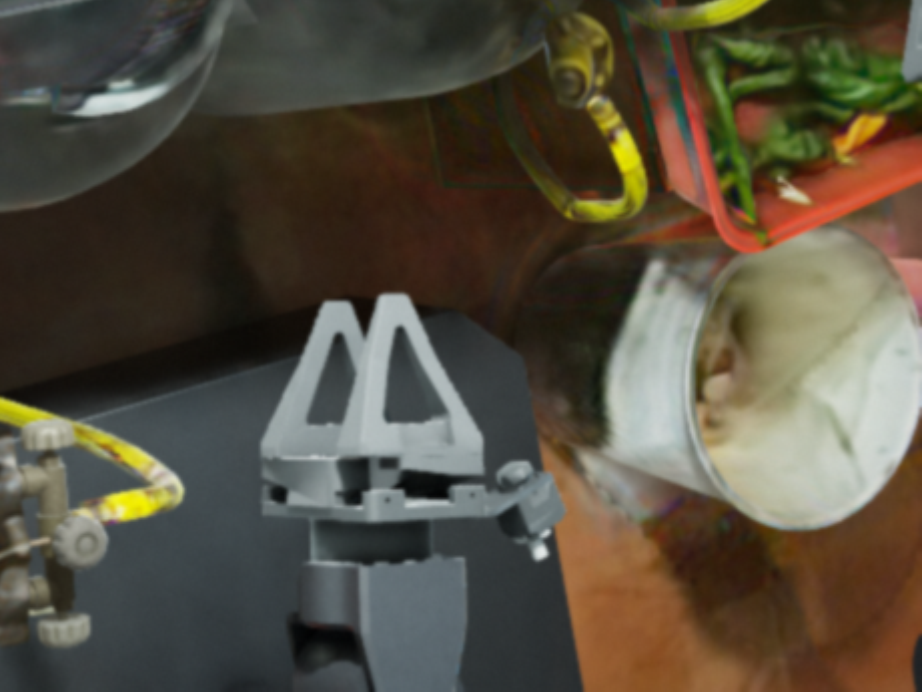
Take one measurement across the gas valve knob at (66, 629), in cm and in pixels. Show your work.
Physical size ≈ 2.8 cm
Endpoints: (38, 629), (90, 629)
Size in pixels = 90 − 38 = 52 px
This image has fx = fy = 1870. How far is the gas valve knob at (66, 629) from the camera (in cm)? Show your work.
Depth = focal length × physical size / size in pixels = 1870 × 2.8 / 52 = 100.7 cm
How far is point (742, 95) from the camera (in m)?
1.61
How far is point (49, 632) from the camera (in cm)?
101.4
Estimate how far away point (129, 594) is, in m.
1.55
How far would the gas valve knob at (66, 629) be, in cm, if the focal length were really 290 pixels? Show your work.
Depth = focal length × physical size / size in pixels = 290 × 2.8 / 52 = 15.6 cm
